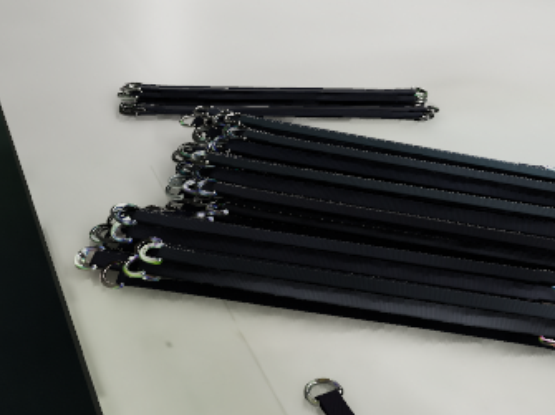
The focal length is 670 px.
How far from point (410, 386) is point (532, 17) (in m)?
1.058

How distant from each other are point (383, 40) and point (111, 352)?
2.642ft

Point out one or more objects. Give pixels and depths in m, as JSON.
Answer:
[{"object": "black strap", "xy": [289, 200], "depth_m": 0.554}]

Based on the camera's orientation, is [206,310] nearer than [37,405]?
Yes

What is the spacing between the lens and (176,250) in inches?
19.94

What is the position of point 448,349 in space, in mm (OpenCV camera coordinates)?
(120, 101, 469)

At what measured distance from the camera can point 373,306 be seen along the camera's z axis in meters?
0.477

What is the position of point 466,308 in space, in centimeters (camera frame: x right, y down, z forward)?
(13.6, 7.3, 48.0)

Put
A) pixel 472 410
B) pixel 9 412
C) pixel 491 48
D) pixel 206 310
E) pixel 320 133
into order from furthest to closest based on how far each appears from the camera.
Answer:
1. pixel 9 412
2. pixel 491 48
3. pixel 320 133
4. pixel 206 310
5. pixel 472 410

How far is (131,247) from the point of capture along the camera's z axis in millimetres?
536

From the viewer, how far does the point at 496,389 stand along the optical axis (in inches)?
17.26

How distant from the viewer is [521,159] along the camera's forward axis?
29.42 inches

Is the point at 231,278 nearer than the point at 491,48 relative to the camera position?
Yes

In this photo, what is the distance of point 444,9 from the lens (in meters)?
1.302

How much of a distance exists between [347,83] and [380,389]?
56.5cm

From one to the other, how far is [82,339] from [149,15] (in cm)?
80.0

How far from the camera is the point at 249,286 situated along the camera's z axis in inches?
19.15

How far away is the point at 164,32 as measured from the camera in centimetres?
105.8
